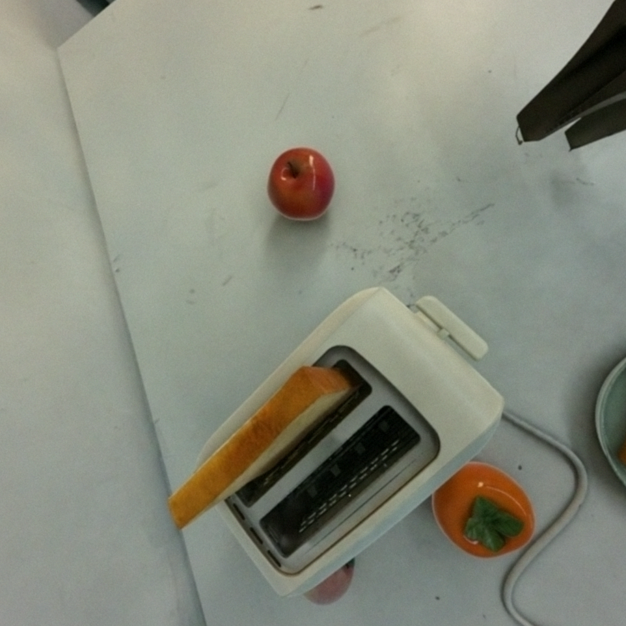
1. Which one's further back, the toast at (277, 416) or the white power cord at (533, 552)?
white power cord
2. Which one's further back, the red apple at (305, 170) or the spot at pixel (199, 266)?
spot at pixel (199, 266)
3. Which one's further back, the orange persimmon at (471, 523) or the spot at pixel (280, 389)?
orange persimmon at (471, 523)
